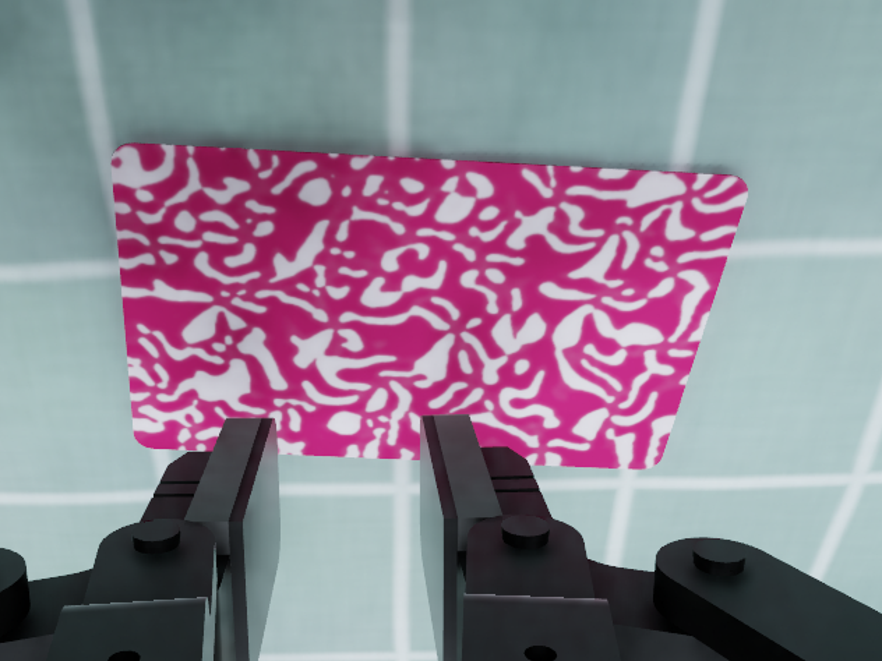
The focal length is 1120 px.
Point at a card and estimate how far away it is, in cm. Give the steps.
Pixel: (482, 250)
Opposite edges: (121, 294), (704, 325)
Apparent size = sqrt((704 - 121)^2 + (325 - 294)^2) = 584 px
Physical size ≈ 8.6 cm
Distance = focal length * physical size / apparent size = 1120 * 8.6 / 584 = 16.5 cm
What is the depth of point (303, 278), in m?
0.160
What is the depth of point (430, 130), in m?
0.148
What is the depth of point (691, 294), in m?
0.162
